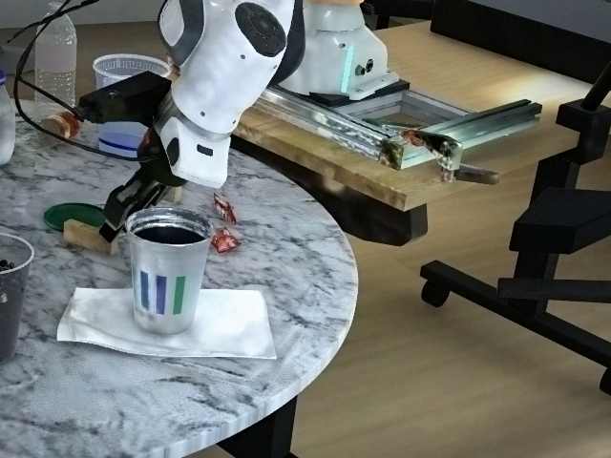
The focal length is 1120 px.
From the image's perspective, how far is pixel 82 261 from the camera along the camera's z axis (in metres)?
1.398

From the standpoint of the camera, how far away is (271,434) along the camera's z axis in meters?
2.079

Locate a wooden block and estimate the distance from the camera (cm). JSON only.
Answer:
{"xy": [72, 233], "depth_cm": 143.5}

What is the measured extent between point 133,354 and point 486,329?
1.831 meters

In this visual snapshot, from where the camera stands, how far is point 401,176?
5.423ft

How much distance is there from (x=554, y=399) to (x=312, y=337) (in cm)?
149.8

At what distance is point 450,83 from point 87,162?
0.765 m

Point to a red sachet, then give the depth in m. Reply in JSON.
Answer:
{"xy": [225, 239], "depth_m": 1.481}

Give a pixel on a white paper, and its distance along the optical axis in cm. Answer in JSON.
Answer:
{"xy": [111, 324], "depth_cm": 125.4}

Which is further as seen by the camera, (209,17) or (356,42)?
(356,42)

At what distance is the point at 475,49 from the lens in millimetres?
2383

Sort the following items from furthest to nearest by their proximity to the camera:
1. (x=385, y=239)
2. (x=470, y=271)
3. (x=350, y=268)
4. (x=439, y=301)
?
(x=470, y=271) > (x=439, y=301) > (x=385, y=239) > (x=350, y=268)

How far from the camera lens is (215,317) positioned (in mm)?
1306

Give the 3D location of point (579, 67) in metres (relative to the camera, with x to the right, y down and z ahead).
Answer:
(0.548, -0.324, 2.239)

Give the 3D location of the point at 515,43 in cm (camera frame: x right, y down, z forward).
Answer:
(43.6, -38.6, 232.6)

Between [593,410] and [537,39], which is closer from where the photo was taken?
[537,39]

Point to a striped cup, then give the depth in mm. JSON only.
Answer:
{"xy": [171, 273], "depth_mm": 1211}

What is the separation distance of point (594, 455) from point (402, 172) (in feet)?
3.599

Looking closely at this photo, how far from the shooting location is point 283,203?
5.370 feet

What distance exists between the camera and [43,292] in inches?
51.86

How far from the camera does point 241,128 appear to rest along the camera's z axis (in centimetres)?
179.1
